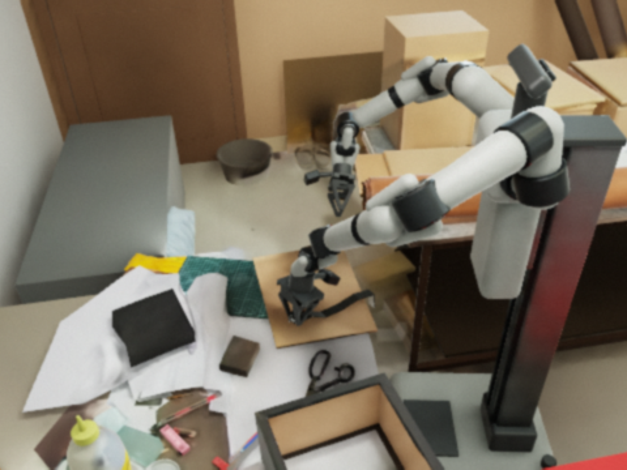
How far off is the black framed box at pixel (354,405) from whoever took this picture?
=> about 1.18 m
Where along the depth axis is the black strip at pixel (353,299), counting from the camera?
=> about 1.53 m
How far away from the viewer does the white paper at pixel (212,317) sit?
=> about 1.47 m
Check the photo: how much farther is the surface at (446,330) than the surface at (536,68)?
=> about 1.10 m
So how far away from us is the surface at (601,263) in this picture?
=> about 2.50 m
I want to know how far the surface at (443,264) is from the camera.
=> about 2.51 m
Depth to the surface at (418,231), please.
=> about 1.04 m
